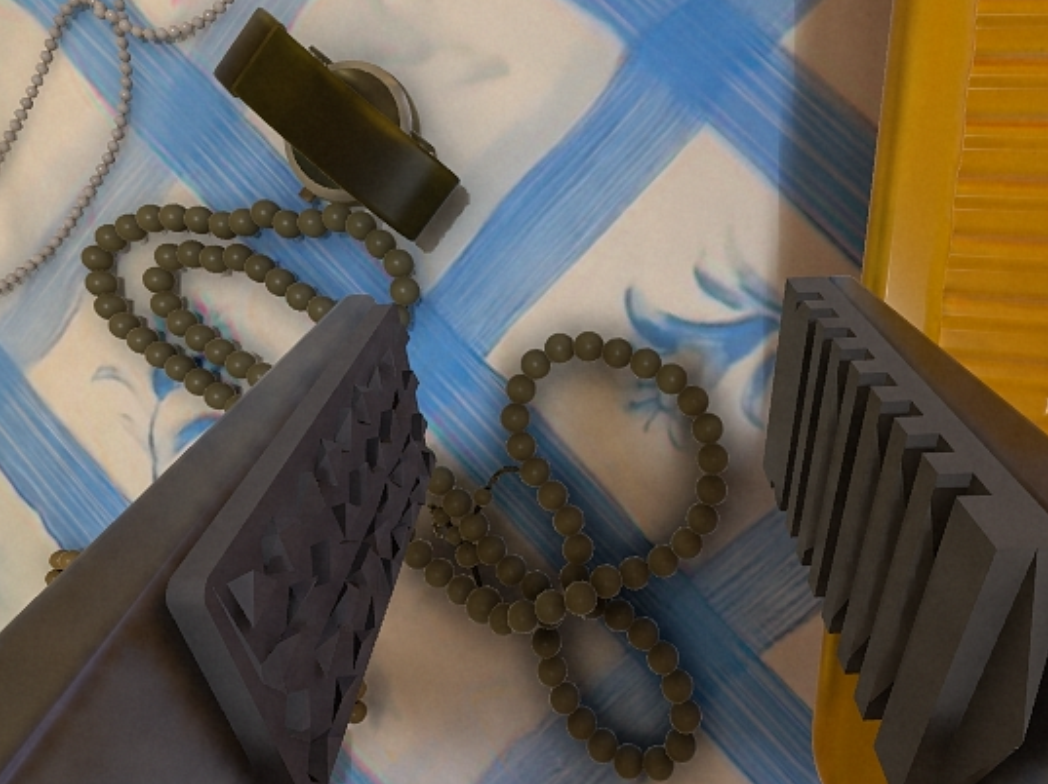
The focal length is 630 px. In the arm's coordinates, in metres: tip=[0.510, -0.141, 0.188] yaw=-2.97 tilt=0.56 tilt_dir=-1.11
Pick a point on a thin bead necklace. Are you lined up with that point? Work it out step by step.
Thin bead necklace: pixel (16, 274)
Spot straight below the gripper: (667, 386)
Offset right in the picture ~ -0.213 m
Offset up in the picture ~ 0.046 m
Picture right, in the arm's axes = (cos(yaw), sin(yaw)) = (cos(-2.97), sin(-2.97)) = (-0.985, -0.171)
Picture up, in the arm's axes = (-sin(yaw), cos(yaw)) = (0.171, -0.985)
Move = offset right * picture right + offset up * picture up = -0.213 * (-0.985, -0.171) + 0.046 * (0.171, -0.985) = (0.218, -0.009) m
New position = tip + move = (0.510, -0.141) + (0.218, -0.009) = (0.728, -0.150) m
Distance to move = sqrt(0.218**2 + (-0.009)**2) = 0.218 m
Lined up (within 0.02 m)? 0.218 >= 0.02, so no
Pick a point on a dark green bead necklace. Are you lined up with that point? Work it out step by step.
Dark green bead necklace: pixel (643, 636)
Spot straight below the gripper: (667, 386)
Offset right in the picture ~ -0.009 m
Offset up in the picture ~ -0.066 m
Picture right, in the arm's axes = (cos(yaw), sin(yaw)) = (cos(-2.97), sin(-2.97)) = (-0.985, -0.171)
Picture up, in the arm's axes = (-sin(yaw), cos(yaw)) = (0.171, -0.985)
Move = offset right * picture right + offset up * picture up = -0.009 * (-0.985, -0.171) + (-0.066) * (0.171, -0.985) = (-0.002, 0.067) m
New position = tip + move = (0.510, -0.141) + (-0.002, 0.067) = (0.508, -0.074) m
Distance to move = sqrt((-0.002)**2 + 0.067**2) = 0.067 m
Lined up (within 0.02 m)? 0.067 >= 0.02, so no
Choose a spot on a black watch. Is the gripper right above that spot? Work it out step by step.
Black watch: pixel (360, 153)
Spot straight below the gripper: (667, 386)
Offset right in the picture ~ -0.073 m
Offset up in the picture ~ 0.062 m
Picture right, in the arm's axes = (cos(yaw), sin(yaw)) = (cos(-2.97), sin(-2.97)) = (-0.985, -0.171)
Picture up, in the arm's axes = (-sin(yaw), cos(yaw)) = (0.171, -0.985)
Move = offset right * picture right + offset up * picture up = -0.073 * (-0.985, -0.171) + 0.062 * (0.171, -0.985) = (0.083, -0.049) m
New position = tip + move = (0.510, -0.141) + (0.083, -0.049) = (0.593, -0.190) m
Distance to move = sqrt(0.083**2 + (-0.049)**2) = 0.096 m
Lined up (within 0.02 m)? 0.096 >= 0.02, so no
